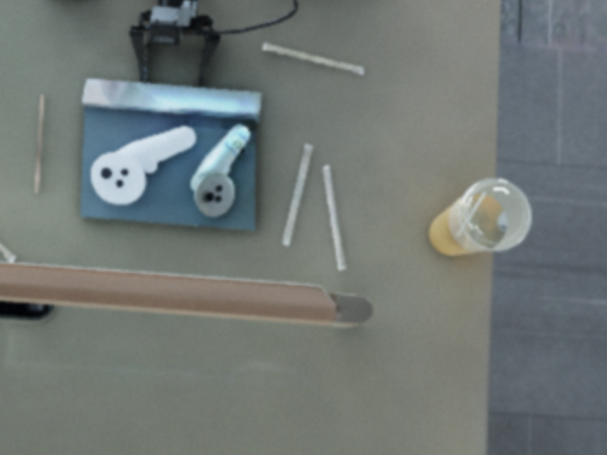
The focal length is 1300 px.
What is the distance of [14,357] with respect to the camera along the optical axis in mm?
1754

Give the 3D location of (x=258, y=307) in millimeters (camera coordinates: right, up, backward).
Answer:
(-58, -100, -1652)

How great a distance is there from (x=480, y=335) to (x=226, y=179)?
0.409 metres

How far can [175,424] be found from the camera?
1.757 meters

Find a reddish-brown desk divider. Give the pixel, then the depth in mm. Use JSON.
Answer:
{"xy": [247, 298], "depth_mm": 1624}

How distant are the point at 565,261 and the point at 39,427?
4.108 ft

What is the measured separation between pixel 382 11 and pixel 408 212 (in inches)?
11.64

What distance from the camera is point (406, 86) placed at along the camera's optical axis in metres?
1.859

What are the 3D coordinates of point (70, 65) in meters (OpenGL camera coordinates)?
(-0.329, 0.228, -1.824)

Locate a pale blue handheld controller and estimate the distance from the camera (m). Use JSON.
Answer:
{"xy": [212, 189], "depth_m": 1.763}

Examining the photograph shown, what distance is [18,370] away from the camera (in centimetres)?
175.1

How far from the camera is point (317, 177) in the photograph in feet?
5.994

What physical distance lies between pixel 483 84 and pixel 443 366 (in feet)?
1.329

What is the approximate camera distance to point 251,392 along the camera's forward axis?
177.2 centimetres

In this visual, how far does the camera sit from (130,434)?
175.0cm

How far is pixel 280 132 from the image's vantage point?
6.014 feet
